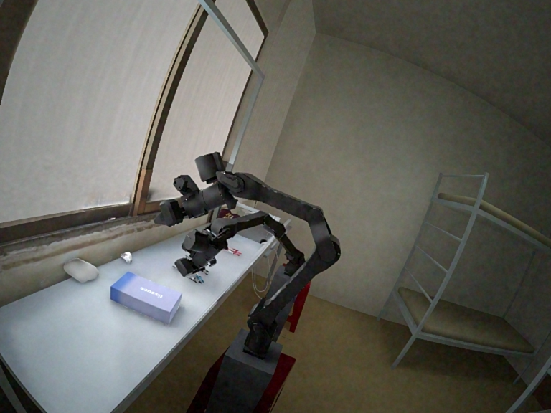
How far is point (157, 145) from me, looking through this camera?
~93.6 cm

Estimate depth: point (265, 357).
~61.1 cm

What's the depth of point (125, 105) in this frame?
~72.6 cm

Of the two, point (176, 30) and point (252, 11), which is closest to the camera?
point (176, 30)

how far between point (233, 361) and point (125, 105)
~87.6 cm

What distance is point (233, 361) from the camera at?
~58.4 cm

What's the as-the-crow-flies distance from point (176, 30) to point (157, 145)?
~47.8 cm

Determine whether point (199, 406) is positioned at a distance of less than 200 cm from the camera. Write 1 for yes and 0 for no.
1

